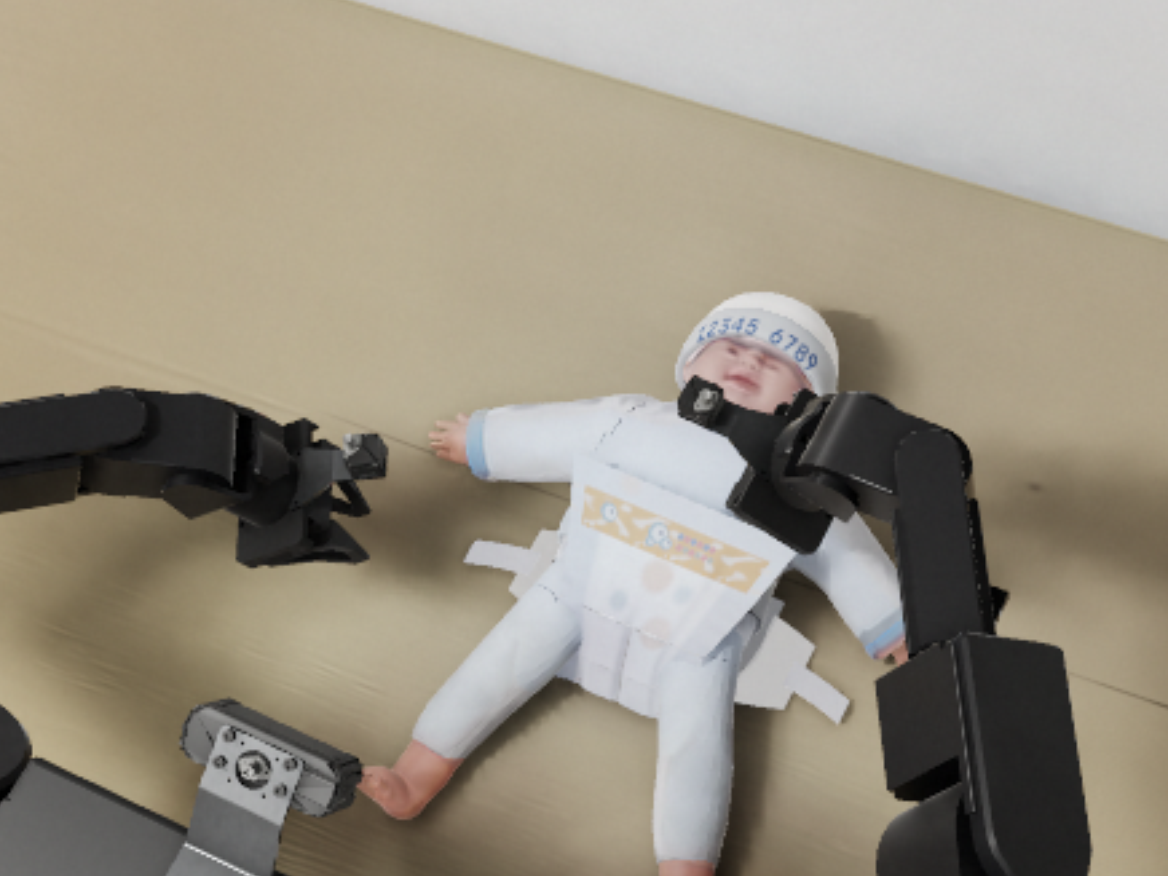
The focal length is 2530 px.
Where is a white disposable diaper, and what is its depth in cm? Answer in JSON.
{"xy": [673, 601], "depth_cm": 190.3}
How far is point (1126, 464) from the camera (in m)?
2.032
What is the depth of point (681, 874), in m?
1.859
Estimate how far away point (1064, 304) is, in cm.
209.9
